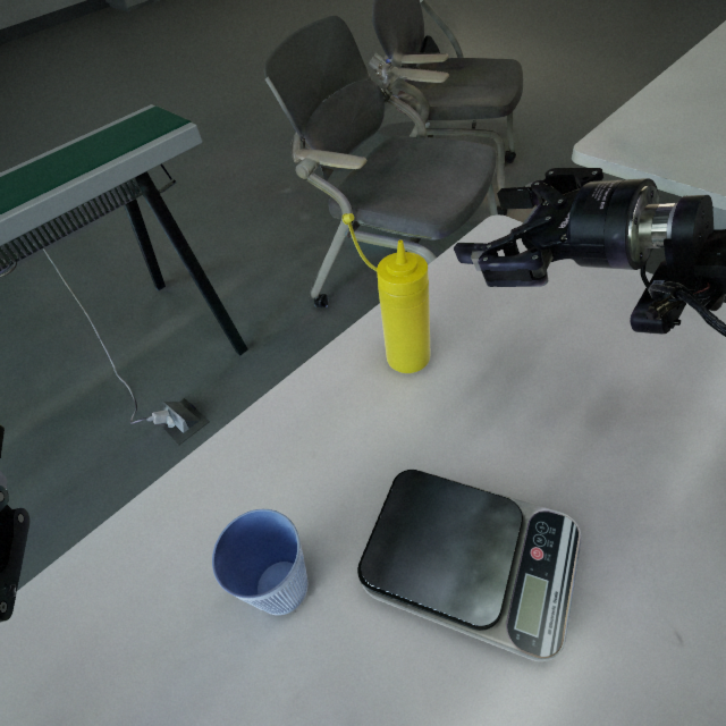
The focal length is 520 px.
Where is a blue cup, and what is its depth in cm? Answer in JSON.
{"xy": [271, 577], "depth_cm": 55.9}
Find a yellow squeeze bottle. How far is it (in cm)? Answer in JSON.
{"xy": [401, 355], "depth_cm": 69.8}
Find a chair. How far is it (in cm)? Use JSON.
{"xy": [404, 177], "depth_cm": 160.3}
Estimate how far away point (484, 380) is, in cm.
70.5
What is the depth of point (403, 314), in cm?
63.7
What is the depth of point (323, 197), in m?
2.421
